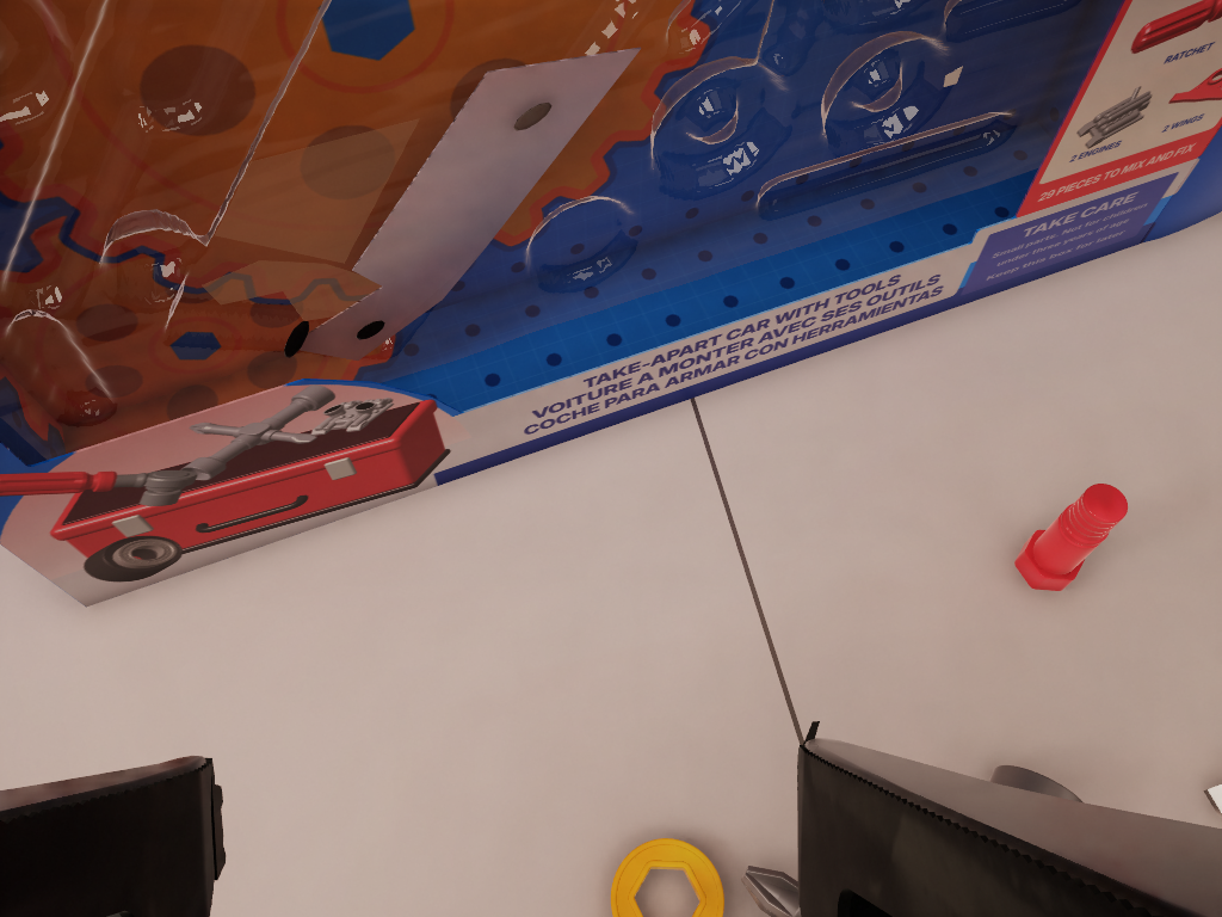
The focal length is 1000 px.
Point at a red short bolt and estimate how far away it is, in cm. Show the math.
Location: (1082, 519)
Endpoints: (1054, 520), (1090, 552)
Size in the image = √((1090 - 1054)² + (552 - 520)²) = 48 px
True size ≈ 1.5 cm
Distance from the camera = focal length × true size / size in the image = 1000 × 1.5 / 48 = 31.2 cm
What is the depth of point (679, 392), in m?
0.38
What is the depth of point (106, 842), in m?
0.08
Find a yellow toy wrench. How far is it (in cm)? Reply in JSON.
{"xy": [711, 888], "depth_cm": 30.2}
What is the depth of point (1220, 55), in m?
0.33
